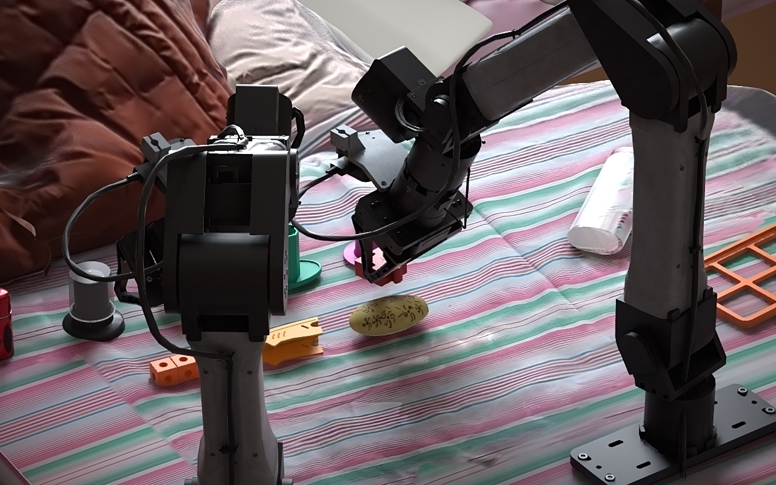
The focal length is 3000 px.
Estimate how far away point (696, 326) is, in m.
2.647
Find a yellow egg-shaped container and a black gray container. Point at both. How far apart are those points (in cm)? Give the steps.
Yellow egg-shaped container: pixel (383, 320), depth: about 286.3 cm
Black gray container: pixel (91, 297), depth: about 285.0 cm
Gap in the image plane: about 27.7 cm
Depth gap = 286.3 - 285.0 = 1.3 cm
Total distance = sqrt(gap in the image plane^2 + depth gap^2) = sqrt(27.7^2 + 1.3^2) = 27.7 cm
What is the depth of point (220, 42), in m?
3.299
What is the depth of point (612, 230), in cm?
299.4
